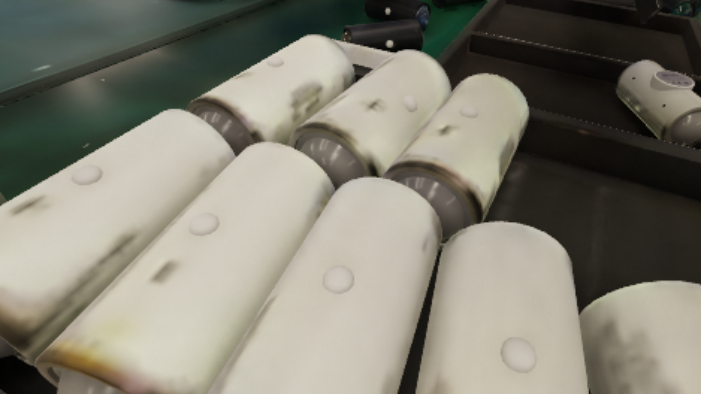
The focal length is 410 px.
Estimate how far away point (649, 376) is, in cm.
11.8
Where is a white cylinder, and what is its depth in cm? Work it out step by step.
Pixel: (341, 344)
Endpoints: (239, 344), (397, 389)
Size in pixels = √((397 - 239)² + (389 - 344)²) = 164 px
Physical size ≈ 4.8 cm
Depth = focal length · physical size / size in pixels = 410 · 4.8 / 164 = 12.0 cm
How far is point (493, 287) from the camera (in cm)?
13.1
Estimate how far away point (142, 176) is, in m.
0.17
